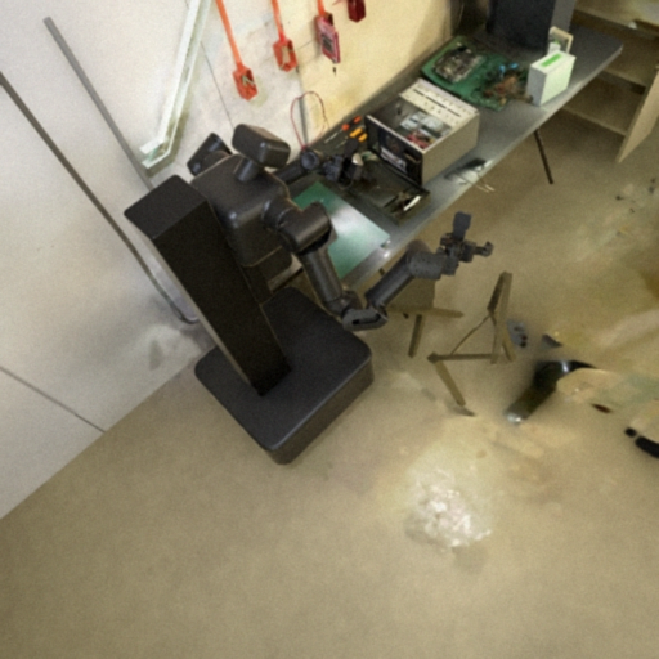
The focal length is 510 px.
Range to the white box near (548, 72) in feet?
6.7 ft
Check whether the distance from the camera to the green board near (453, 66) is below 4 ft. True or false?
false
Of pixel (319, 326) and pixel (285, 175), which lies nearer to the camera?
pixel (285, 175)
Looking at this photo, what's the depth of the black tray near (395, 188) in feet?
6.7 ft
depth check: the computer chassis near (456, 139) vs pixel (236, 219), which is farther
the computer chassis near (456, 139)
